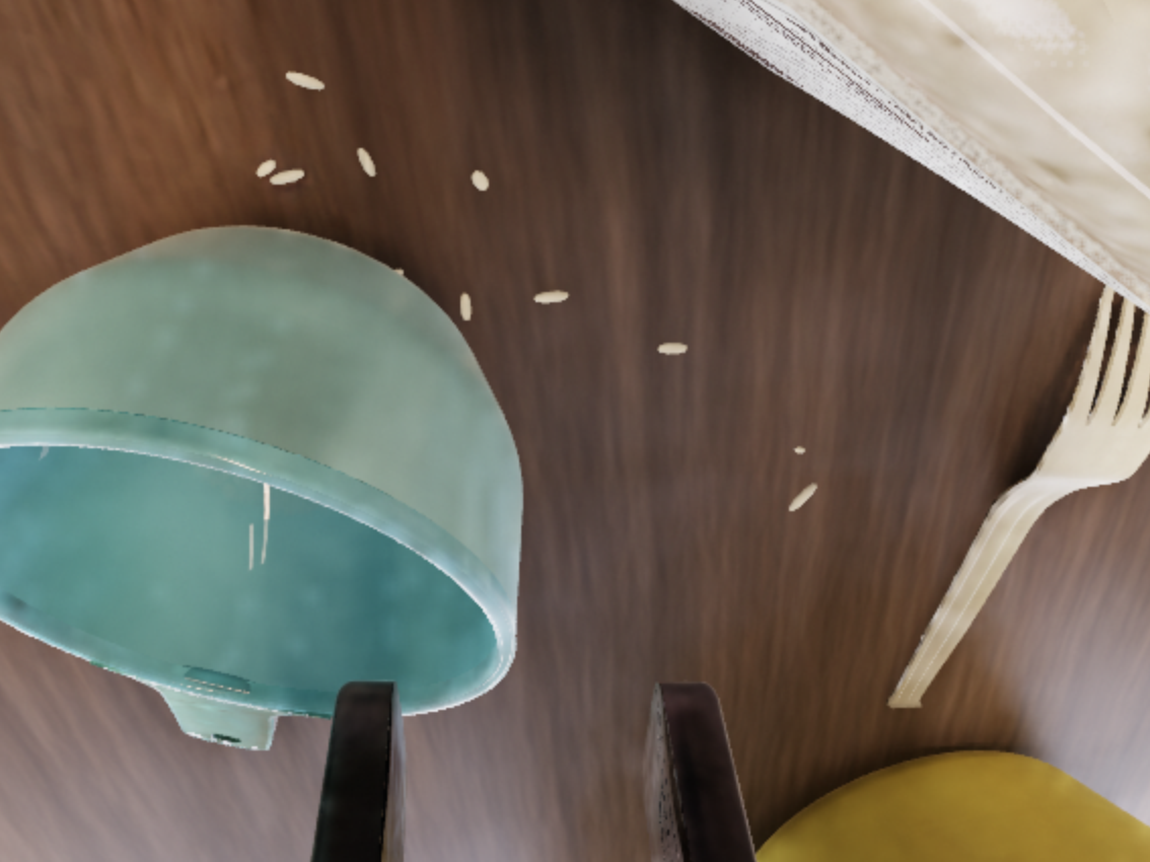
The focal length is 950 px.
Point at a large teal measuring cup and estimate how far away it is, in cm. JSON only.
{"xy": [98, 475], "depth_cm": 17.5}
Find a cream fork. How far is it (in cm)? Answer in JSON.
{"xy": [1130, 439], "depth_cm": 22.0}
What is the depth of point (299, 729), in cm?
25.0
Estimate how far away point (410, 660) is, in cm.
17.2
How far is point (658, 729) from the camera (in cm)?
11.0
